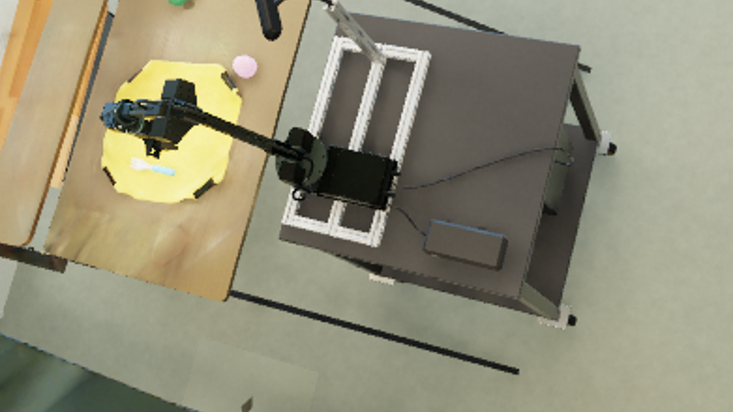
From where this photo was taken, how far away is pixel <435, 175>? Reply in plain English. The depth of pixel <435, 175> is 1.93 meters.
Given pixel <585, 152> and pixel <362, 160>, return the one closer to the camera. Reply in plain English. Weighing pixel <585, 152> against pixel <362, 160> for camera distance, the nearer is pixel <362, 160>.
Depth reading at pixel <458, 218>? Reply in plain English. Pixel <458, 218> has a depth from the camera of 1.90 meters.
